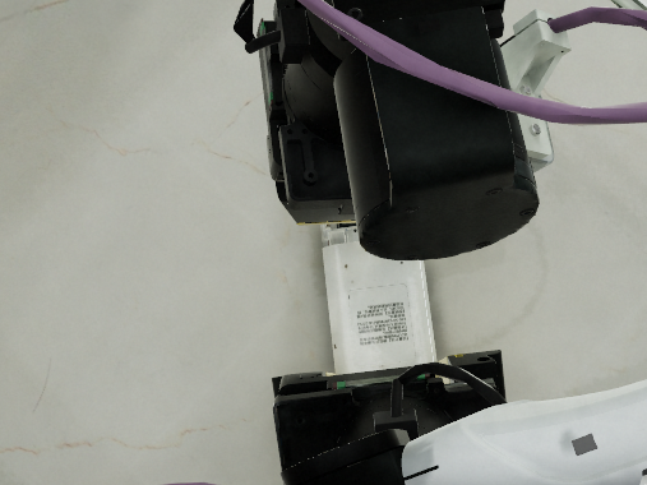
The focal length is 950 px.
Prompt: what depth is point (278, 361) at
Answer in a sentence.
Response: From where the picture was taken, point (278, 361) is about 52.1cm away.

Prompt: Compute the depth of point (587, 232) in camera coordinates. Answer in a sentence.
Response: The depth of point (587, 232) is 52.7cm.

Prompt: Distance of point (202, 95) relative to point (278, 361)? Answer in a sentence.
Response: Between point (278, 361) and point (202, 95), the distance is 16.4cm.

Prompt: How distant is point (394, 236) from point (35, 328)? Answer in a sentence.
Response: Taking depth into account, point (35, 328) and point (394, 236) are 30.5cm apart.

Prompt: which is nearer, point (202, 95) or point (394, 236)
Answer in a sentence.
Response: Of point (202, 95) and point (394, 236), the one in front from the camera's view is point (394, 236).

